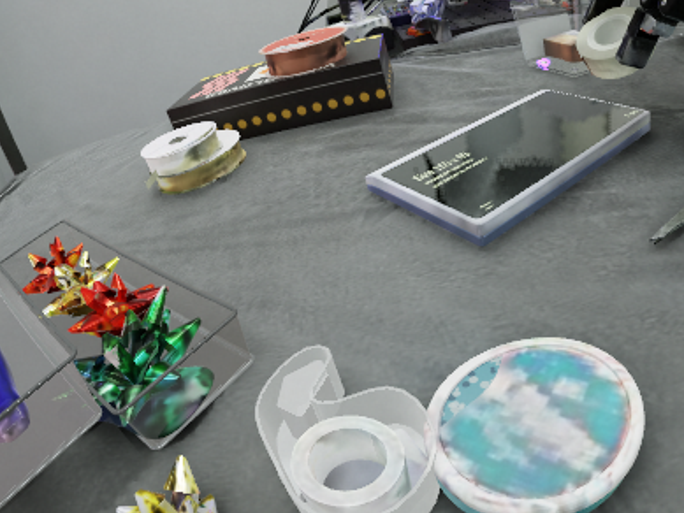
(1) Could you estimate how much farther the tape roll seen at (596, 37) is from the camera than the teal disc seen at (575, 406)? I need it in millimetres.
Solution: 136 mm.
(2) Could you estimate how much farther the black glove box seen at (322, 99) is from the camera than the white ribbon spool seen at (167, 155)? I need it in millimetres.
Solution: 78 mm.
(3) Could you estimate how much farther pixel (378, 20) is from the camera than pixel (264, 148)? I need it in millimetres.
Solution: 229 mm.
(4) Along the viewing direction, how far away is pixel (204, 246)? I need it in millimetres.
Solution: 379 mm.
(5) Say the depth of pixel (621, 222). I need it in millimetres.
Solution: 272 mm.
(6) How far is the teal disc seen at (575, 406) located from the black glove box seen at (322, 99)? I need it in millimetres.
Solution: 427 mm.
